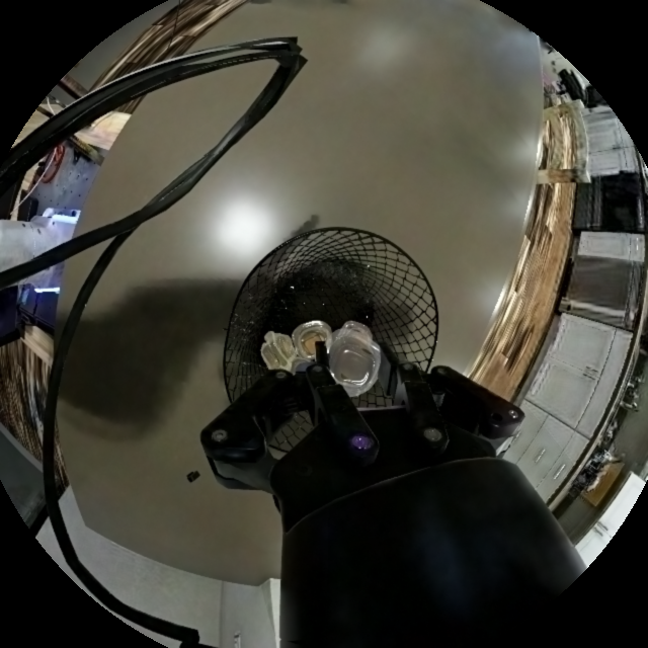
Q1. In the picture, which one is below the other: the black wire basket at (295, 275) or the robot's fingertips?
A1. In the picture, the robot's fingertips are below the black wire basket at (295, 275).

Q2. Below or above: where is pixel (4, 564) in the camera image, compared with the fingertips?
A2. In the camera image, pixel (4, 564) is below the fingertips.

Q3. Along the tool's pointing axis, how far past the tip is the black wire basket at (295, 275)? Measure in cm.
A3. Moving straight along its axis, the tool tip reaches the level of the black wire basket at (295, 275) after 11.9 centimetres.

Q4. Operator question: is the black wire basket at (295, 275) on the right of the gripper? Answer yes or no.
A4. No

